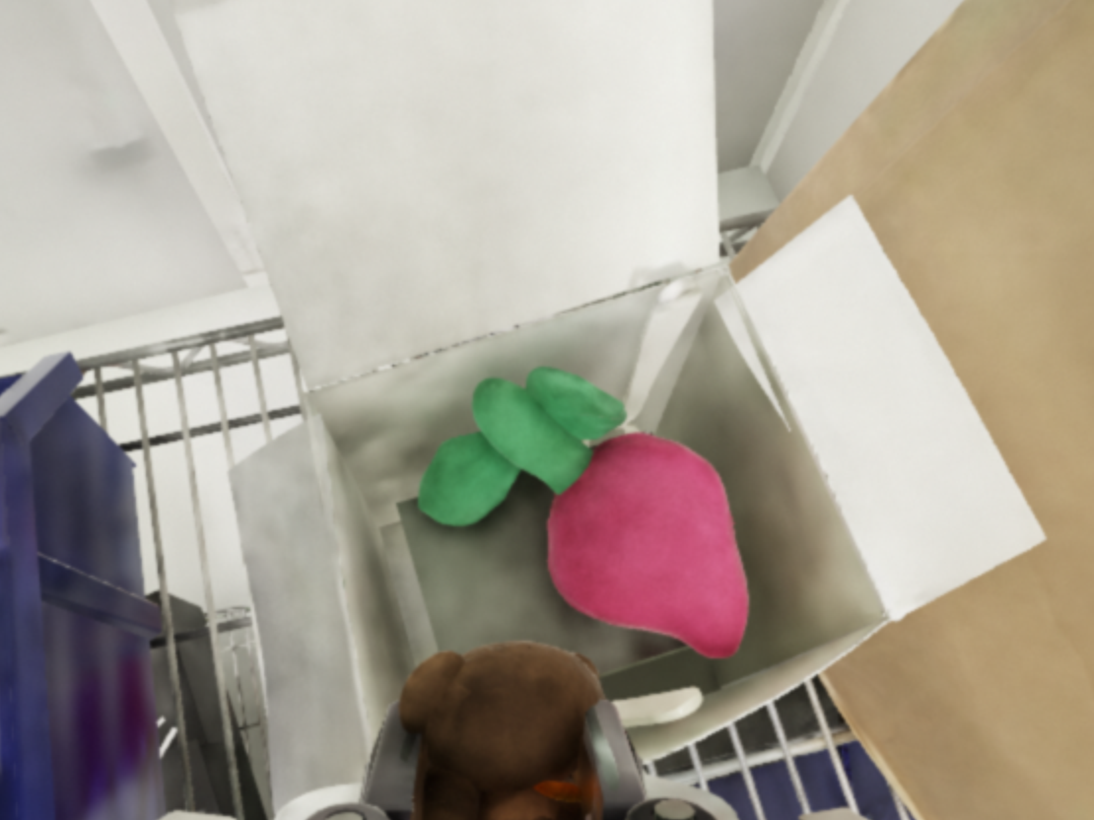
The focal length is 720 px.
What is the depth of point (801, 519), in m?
0.230
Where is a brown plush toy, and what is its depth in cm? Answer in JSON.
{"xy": [515, 726], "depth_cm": 11.9}
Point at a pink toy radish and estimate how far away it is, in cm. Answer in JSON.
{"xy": [663, 531], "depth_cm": 21.5}
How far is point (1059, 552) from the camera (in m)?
0.217
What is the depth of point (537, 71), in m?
0.196
